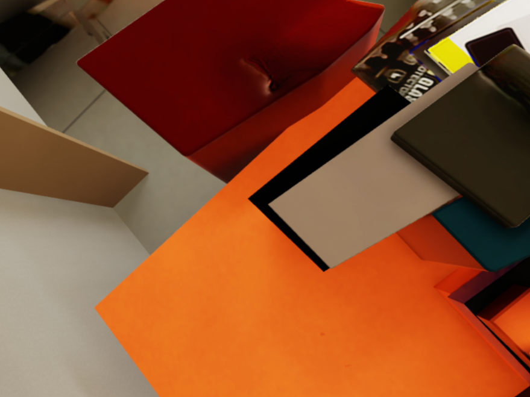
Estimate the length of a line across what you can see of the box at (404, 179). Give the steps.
True span ≈ 6.3 cm
Endpoints: (370, 132), (428, 213)
Apparent span = √((428 − 370)² + (213 − 132)²) = 100 px
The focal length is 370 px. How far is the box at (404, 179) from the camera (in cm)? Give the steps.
Depth = focal length × true span ÷ apparent span = 370 × 6.3 ÷ 100 = 23.3 cm
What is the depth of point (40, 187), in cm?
87.3
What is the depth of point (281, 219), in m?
0.258
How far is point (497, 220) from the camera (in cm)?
21.7
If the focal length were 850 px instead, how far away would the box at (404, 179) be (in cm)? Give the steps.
Depth = focal length × true span ÷ apparent span = 850 × 6.3 ÷ 100 = 53.5 cm
